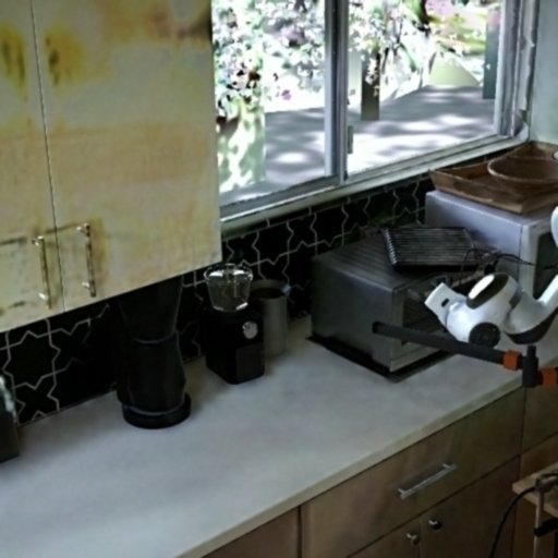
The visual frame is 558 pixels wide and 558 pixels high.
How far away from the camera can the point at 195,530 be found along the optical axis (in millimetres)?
2053

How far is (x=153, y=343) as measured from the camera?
235.1 cm

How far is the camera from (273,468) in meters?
2.25

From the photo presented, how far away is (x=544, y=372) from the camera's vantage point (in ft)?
6.02

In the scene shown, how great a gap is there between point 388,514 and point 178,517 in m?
0.57

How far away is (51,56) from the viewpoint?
5.939ft

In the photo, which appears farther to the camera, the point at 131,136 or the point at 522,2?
the point at 522,2

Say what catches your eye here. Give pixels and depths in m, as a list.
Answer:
- coffee grinder [226, 349]: 2.569 m
- wooden bowl [518, 171]: 3.132 m
- coffee maker [158, 374]: 2.370 m
- ribbed baking tray [420, 253]: 2.658 m
- counter drawer [387, 489]: 2.384 m

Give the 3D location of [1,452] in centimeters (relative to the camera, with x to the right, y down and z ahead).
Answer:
(-62.1, 38.9, 227.8)

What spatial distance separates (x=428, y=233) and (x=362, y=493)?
0.81 meters

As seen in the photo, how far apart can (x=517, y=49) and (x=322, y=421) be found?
1627mm

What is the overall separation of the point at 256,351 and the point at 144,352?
0.35 m

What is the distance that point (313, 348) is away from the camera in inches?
109.86

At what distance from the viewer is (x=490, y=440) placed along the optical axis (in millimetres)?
2625

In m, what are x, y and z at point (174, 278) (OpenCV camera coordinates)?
(-0.235, -0.001, 2.297)

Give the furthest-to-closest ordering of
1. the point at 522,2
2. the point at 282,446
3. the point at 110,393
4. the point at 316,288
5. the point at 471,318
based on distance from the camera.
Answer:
the point at 522,2, the point at 316,288, the point at 110,393, the point at 282,446, the point at 471,318

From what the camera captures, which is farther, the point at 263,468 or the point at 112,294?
the point at 263,468

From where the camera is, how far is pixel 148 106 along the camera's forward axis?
1976 mm
